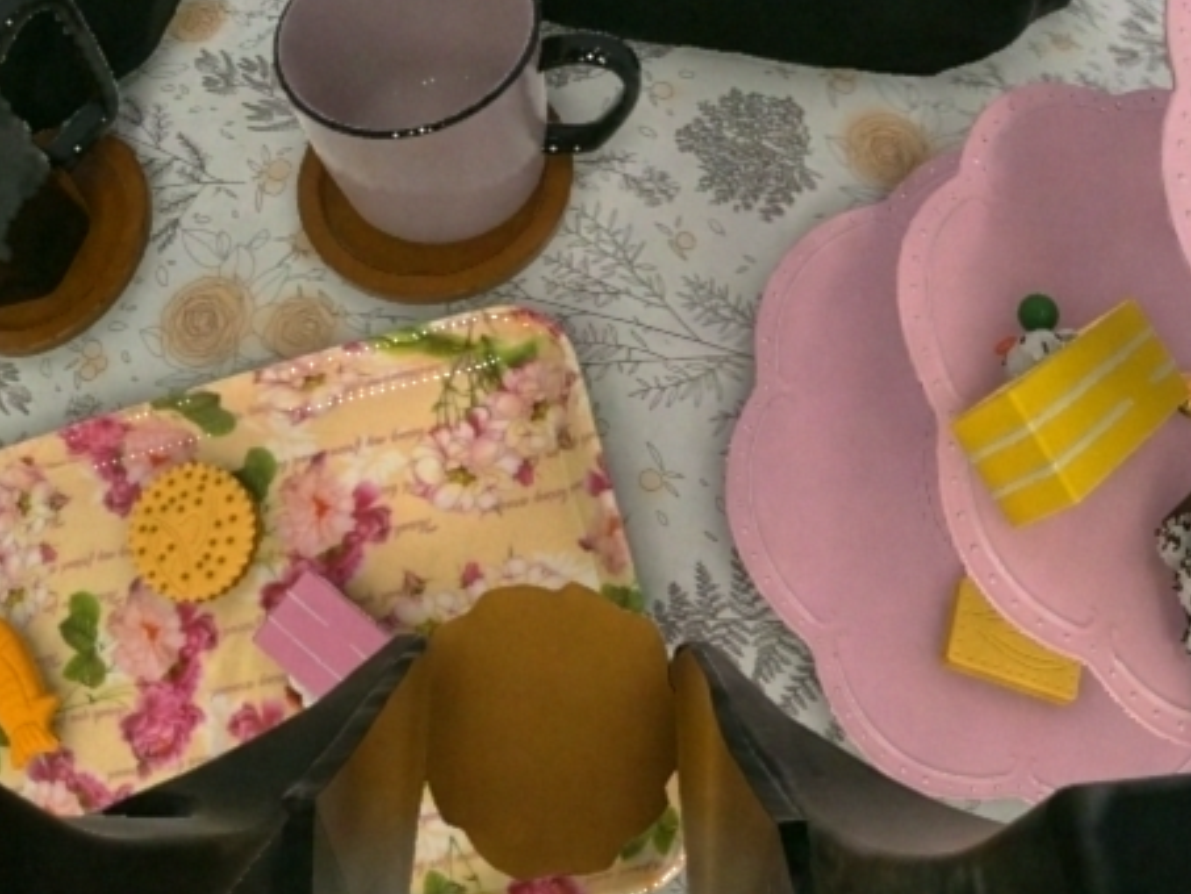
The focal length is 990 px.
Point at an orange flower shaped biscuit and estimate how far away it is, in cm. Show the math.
Position in the image: (500, 769)
Endpoints: (552, 588), (552, 875)
Size in pixels = 875 - 588 = 287 px
Actual size ≈ 4.3 cm
Depth = focal length * actual size / size in pixels = 990 * 4.3 / 287 = 14.8 cm
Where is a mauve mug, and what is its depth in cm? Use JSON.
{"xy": [364, 64], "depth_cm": 35.4}
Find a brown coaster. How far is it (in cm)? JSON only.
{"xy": [101, 282], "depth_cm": 37.1}
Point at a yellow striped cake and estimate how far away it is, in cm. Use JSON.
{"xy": [1097, 390], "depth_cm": 21.3}
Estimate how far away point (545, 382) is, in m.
0.357
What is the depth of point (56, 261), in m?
0.364
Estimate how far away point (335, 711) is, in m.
0.108
